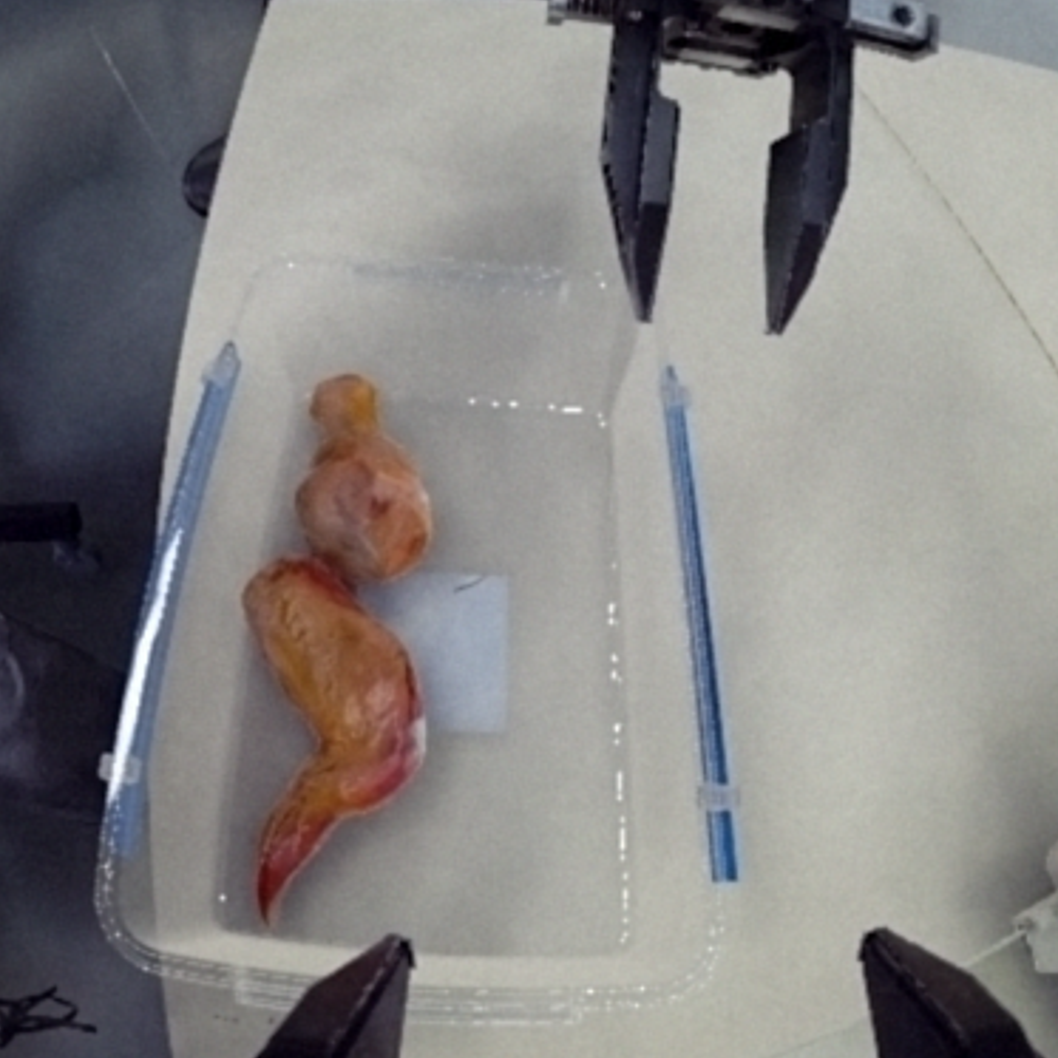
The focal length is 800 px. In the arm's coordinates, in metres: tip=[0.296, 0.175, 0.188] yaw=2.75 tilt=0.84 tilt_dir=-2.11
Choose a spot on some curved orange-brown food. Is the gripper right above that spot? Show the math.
Curved orange-brown food: pixel (307, 656)
Where the gripper would land: (550, 958)
Error right in the image ≈ -0.068 m
Error up in the image ≈ 0.073 m
Image right, in the arm's axes = (cos(yaw), sin(yaw)) = (cos(2.75), sin(2.75)) = (-0.924, 0.382)
Image up, in the arm's axes = (-sin(yaw), cos(yaw)) = (-0.382, -0.924)
Move = error right × image right + error up × image up = -0.068 × (-0.924, 0.382) + 0.073 × (-0.382, -0.924) = (0.035, -0.093) m
Goal = tip + move = (0.296, 0.175) + (0.035, -0.093) = (0.331, 0.082) m
Length of the move = √(0.035² + (-0.093)²) = 0.099 m
Lined up (within 0.02 m)? 0.099 ≥ 0.02, so no
